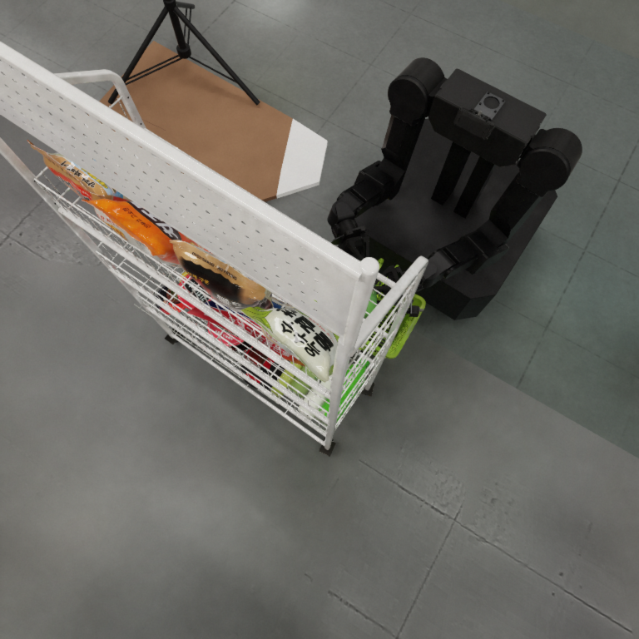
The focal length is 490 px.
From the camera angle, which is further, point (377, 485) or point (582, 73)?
point (582, 73)

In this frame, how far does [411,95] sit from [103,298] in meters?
1.346

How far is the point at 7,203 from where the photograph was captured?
2.051m

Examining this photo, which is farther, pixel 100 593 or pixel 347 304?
pixel 100 593

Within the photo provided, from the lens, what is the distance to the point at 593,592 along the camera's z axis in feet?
5.146

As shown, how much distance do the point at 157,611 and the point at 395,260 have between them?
1389 mm

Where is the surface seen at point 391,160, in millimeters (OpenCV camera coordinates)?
(232, -514, 1580)

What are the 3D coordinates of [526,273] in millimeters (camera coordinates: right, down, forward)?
(827, -185, 1960)

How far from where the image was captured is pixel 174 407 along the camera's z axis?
176.2 centimetres

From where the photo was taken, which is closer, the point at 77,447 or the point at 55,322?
the point at 77,447

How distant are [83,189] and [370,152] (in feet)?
5.074

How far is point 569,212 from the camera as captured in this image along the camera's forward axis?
206.0cm

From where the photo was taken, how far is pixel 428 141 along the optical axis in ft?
6.163

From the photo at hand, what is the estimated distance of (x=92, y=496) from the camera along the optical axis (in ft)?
5.432

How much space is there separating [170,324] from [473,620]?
1.322 metres

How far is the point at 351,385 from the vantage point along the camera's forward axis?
1.358 meters

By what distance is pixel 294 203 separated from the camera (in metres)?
2.063

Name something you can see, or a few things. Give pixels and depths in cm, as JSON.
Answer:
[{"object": "black tripod stand", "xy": [181, 45], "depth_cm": 215.0}, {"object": "white rack", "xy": [349, 278], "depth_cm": 40.0}]
